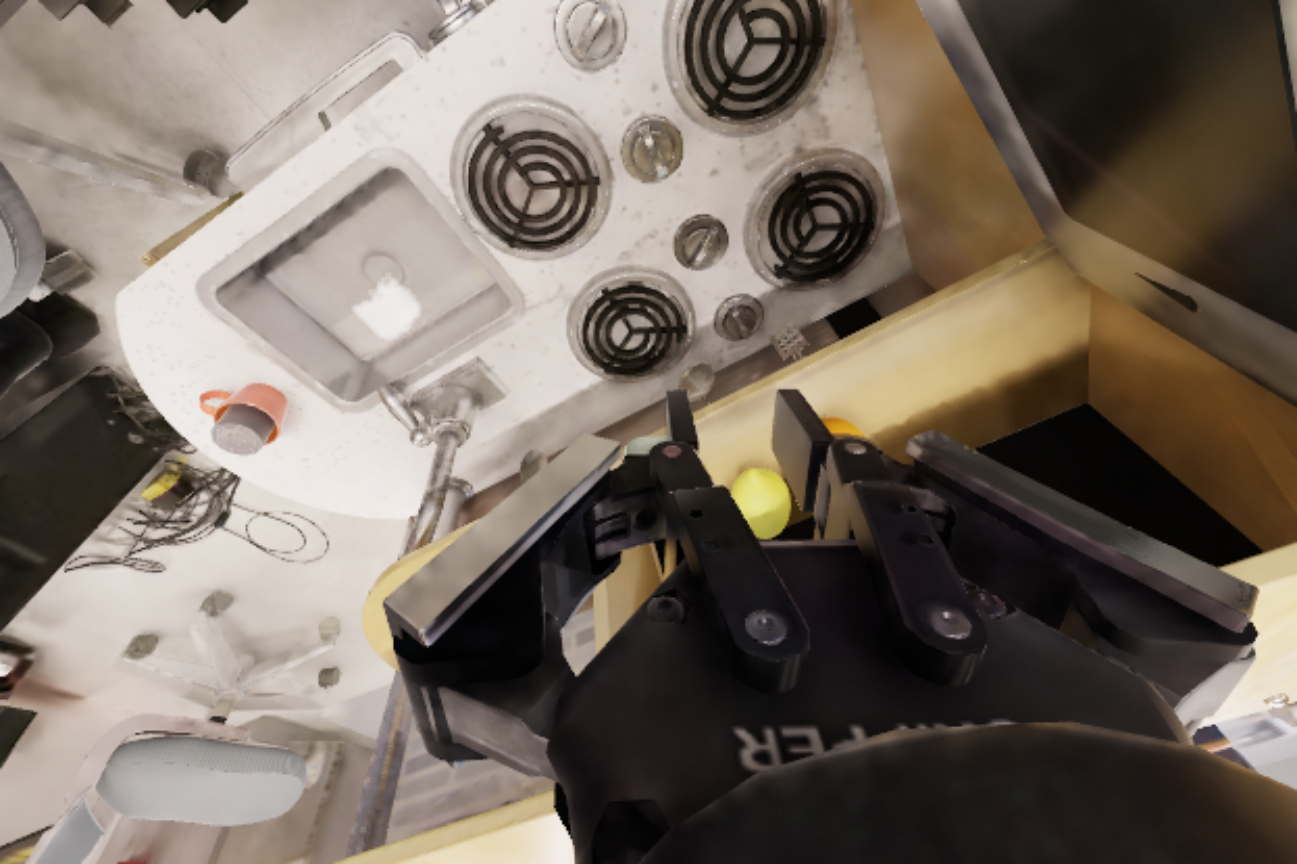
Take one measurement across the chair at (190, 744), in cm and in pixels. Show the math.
True size ~ 50.2 cm
Edge pixels: (131, 717), (299, 796)
Size in pixels = sqrt((299 - 131)**2 + (796 - 717)**2) = 186 px
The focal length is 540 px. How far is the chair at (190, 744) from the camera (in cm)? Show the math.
Depth = focal length * true size / size in pixels = 540 * 50.2 / 186 = 145.7 cm
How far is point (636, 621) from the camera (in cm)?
8.3
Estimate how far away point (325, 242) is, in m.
0.536
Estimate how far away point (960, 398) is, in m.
0.340
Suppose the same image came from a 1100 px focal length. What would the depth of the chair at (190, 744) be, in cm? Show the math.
Depth = focal length * true size / size in pixels = 1100 * 50.2 / 186 = 296.9 cm
